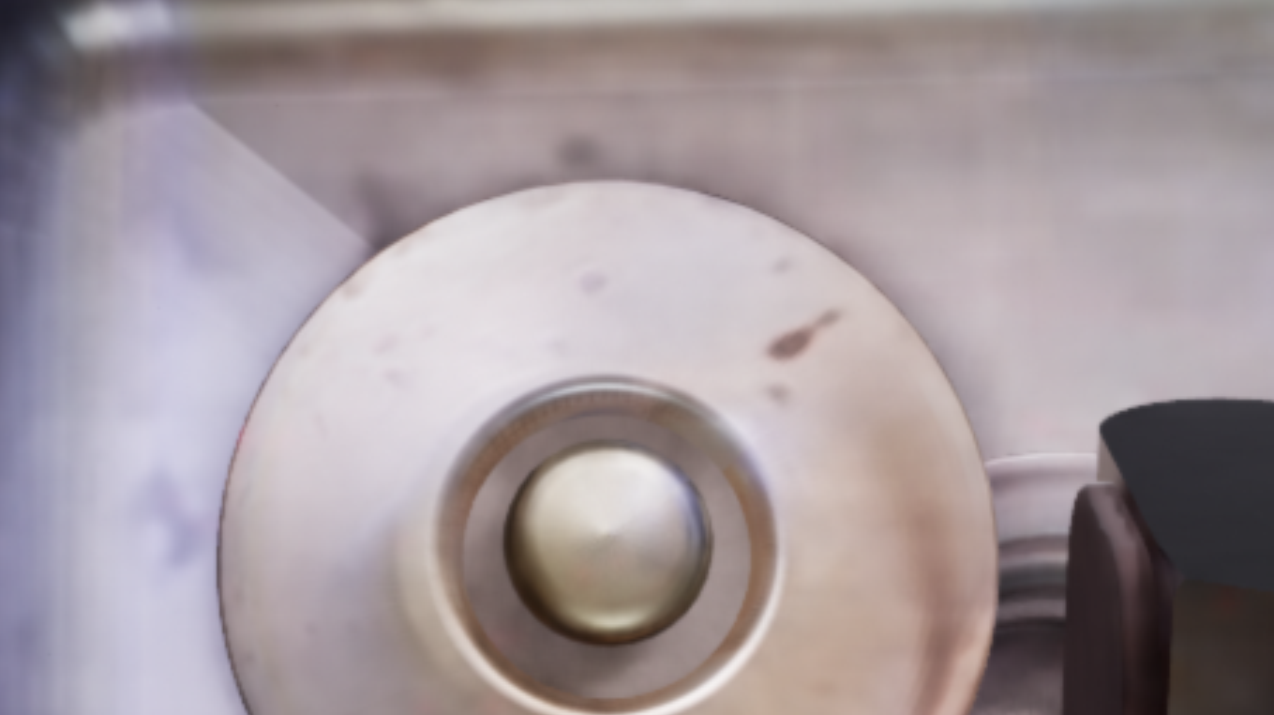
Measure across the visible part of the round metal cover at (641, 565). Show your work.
Real span ~ 12.5 cm
Edges: (216, 565), (997, 565)
Span in pixels = 997 - 216 = 781 px
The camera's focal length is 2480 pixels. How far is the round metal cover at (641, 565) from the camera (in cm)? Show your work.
Depth = focal length * real span / span in pixels = 2480 * 12.5 / 781 = 39.7 cm
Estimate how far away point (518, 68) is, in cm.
41.4
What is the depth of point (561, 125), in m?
0.413
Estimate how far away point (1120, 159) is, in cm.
41.1
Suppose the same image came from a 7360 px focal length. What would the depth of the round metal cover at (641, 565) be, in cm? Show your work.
Depth = focal length * real span / span in pixels = 7360 * 12.5 / 781 = 117.8 cm
